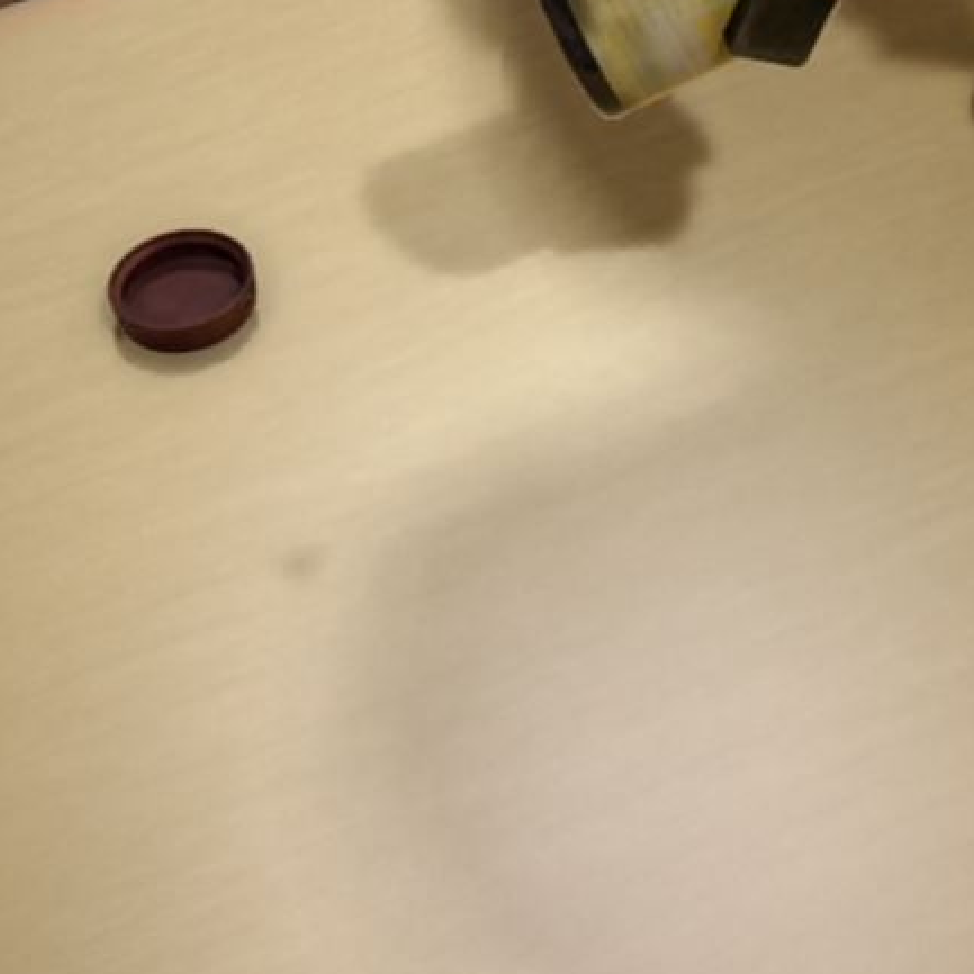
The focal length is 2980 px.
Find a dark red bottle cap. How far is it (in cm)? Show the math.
Pixel: (172, 311)
Opposite edges: (107, 291), (255, 291)
Size in the image = 255 - 107 = 148 px
Physical size ≈ 4.2 cm
Distance from the camera = focal length * physical size / size in the image = 2980 * 4.2 / 148 = 84.6 cm
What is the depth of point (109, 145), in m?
0.907
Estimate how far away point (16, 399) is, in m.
0.832
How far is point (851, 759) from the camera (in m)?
0.726
